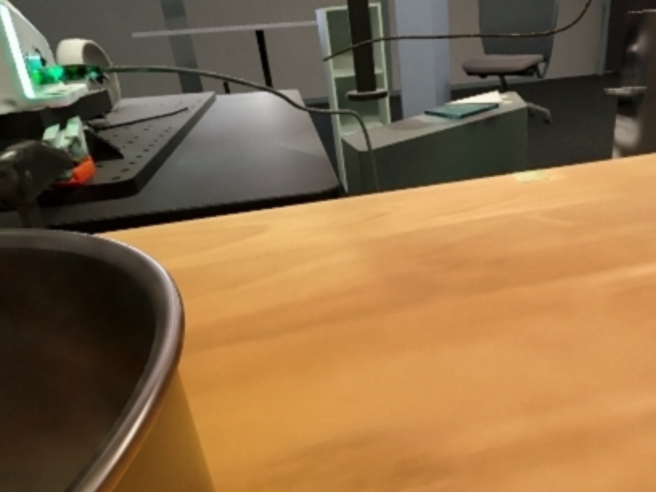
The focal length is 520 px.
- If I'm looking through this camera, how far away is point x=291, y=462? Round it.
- ~12 centimetres
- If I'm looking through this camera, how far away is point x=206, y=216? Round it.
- ~38 centimetres
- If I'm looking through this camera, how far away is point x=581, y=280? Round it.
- ~18 centimetres
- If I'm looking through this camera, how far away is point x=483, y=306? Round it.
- ~18 centimetres
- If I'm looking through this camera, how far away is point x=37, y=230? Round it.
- ~9 centimetres
